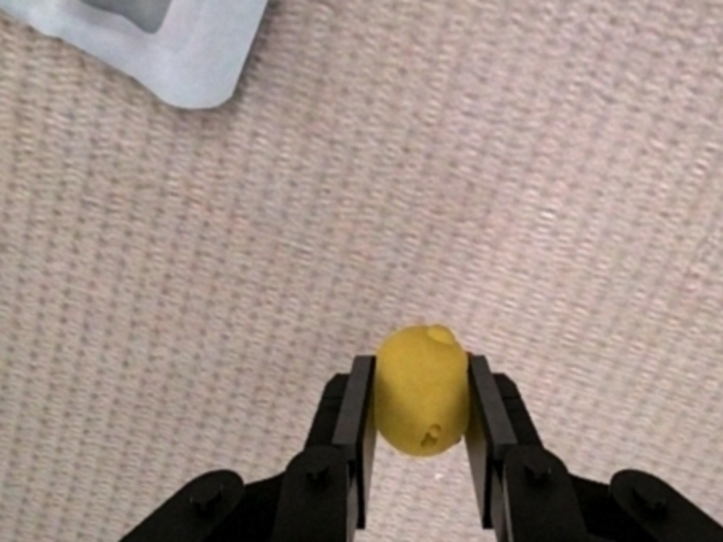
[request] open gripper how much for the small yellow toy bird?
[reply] Close to 2.5 cm.
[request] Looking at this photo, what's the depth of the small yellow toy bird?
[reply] I'd say 10.2 cm.
